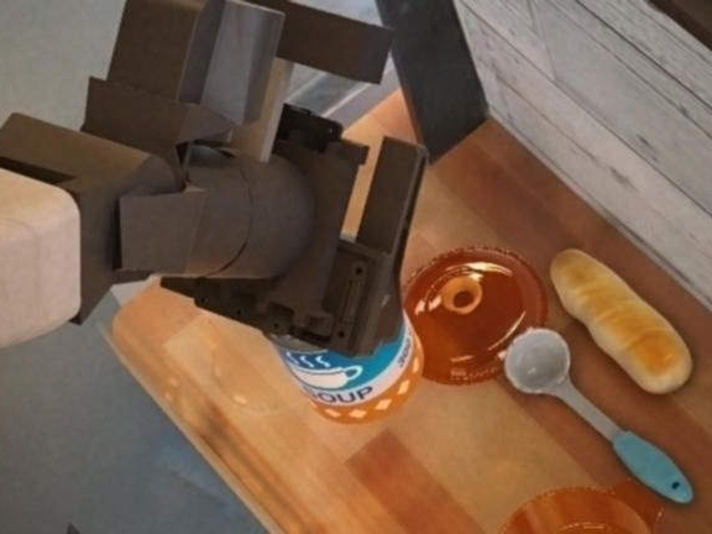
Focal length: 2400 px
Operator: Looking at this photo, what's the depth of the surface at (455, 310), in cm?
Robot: 128 cm
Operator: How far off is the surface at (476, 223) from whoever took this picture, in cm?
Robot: 134 cm
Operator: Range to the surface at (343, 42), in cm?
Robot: 103 cm
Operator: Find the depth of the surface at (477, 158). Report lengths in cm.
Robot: 136 cm
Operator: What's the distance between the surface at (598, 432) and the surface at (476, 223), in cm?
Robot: 15 cm
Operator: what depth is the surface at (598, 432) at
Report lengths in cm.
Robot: 125 cm
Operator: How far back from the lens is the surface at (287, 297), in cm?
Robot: 108 cm
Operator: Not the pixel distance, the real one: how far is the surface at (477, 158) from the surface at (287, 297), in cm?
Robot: 31 cm
